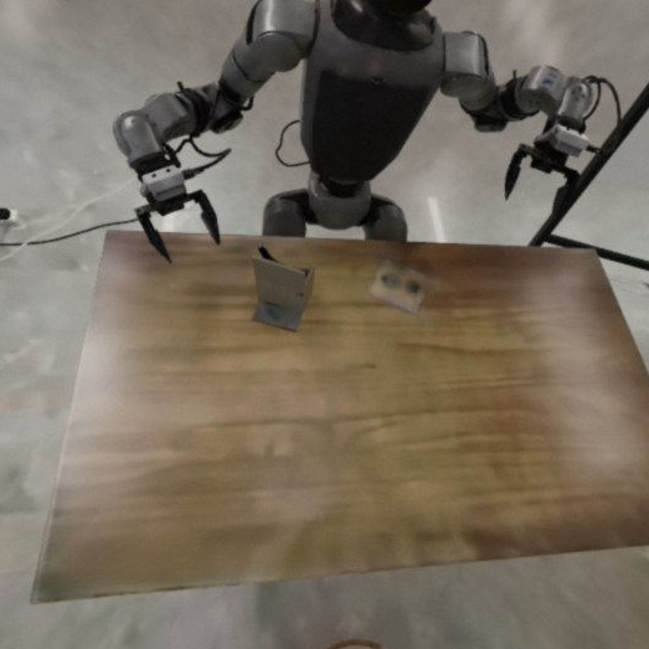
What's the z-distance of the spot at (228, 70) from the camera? 745 millimeters
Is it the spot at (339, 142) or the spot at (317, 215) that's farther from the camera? The spot at (317, 215)
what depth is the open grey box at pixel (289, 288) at 743 millimeters
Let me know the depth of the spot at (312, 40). 694 millimeters
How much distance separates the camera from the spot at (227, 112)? 806 millimeters
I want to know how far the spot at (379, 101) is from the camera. 717 millimeters
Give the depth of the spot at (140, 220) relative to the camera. 703 millimeters
